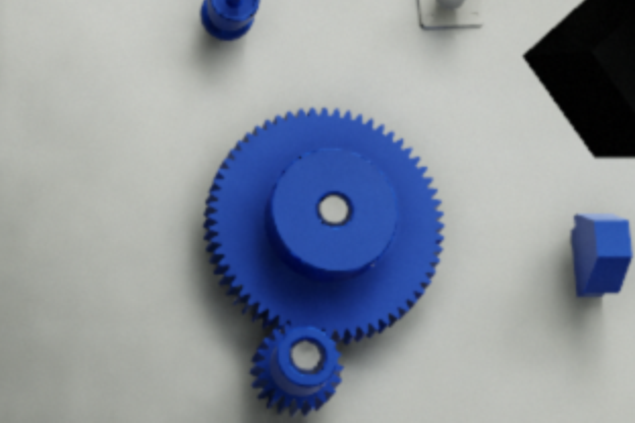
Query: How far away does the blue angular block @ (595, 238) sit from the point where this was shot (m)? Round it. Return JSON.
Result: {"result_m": 0.74}
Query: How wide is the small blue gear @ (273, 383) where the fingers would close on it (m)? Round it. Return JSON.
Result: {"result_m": 0.02}
